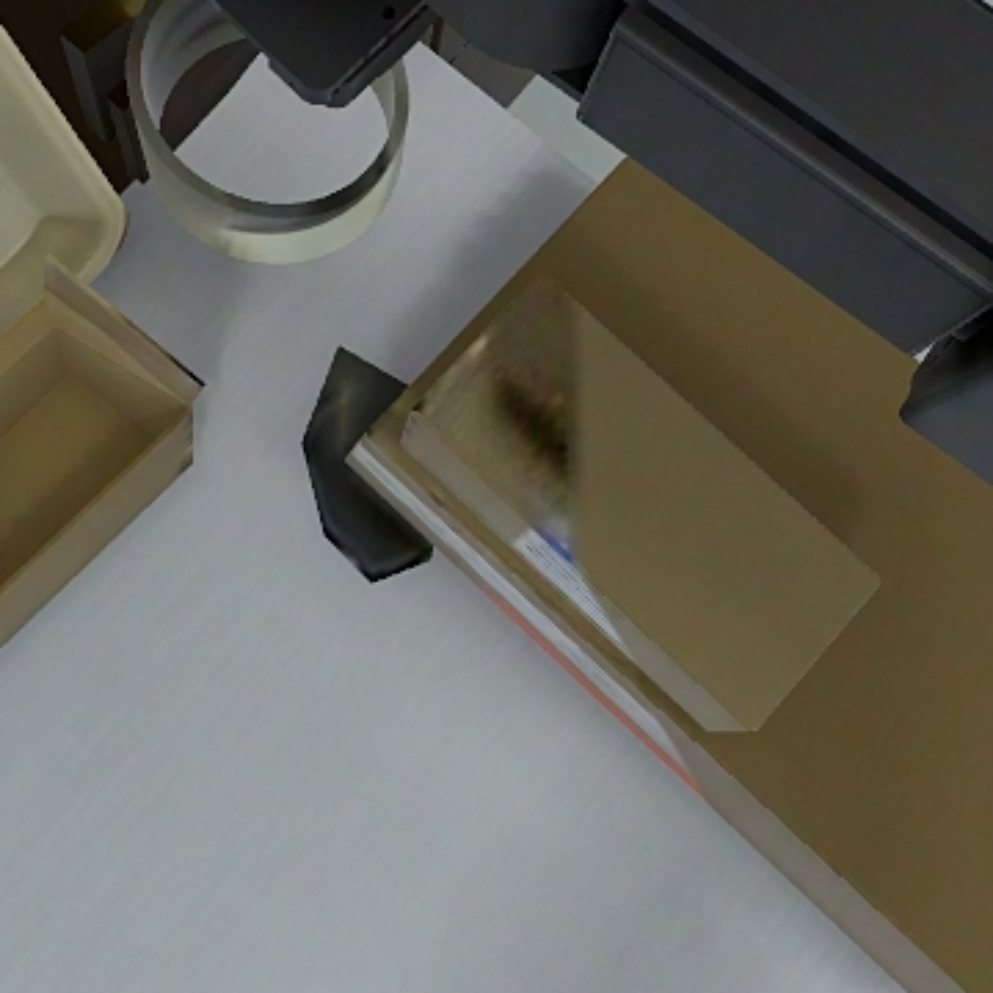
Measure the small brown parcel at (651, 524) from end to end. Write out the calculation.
Real size ~ 16.0 cm
Edges: (463, 352), (807, 667)
Size in pixels = sqrt((807 - 463)**2 + (667 - 352)**2) = 466 px
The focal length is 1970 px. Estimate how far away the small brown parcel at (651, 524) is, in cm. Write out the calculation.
Depth = focal length * real size / size in pixels = 1970 * 16.0 / 466 = 67.6 cm
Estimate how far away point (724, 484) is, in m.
0.685
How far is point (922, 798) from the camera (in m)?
0.737
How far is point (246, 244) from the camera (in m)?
0.623
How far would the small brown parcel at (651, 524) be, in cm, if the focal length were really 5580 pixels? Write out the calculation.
Depth = focal length * real size / size in pixels = 5580 * 16.0 / 466 = 191.6 cm
